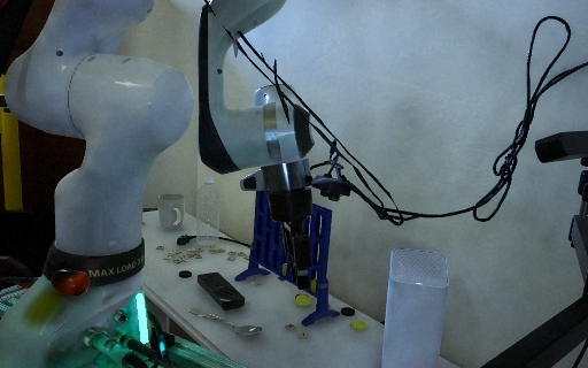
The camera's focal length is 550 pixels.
what depth is the black remote control at (222, 294) at
Measure in millimetres.
1216 millimetres.
Report the depth value at the white router at (408, 296). Measure in millimetres.
953 millimetres.
Ranking the cup at (168, 204) and the spoon at (240, 330) by distance from the camera, which comes out farther?
The cup.
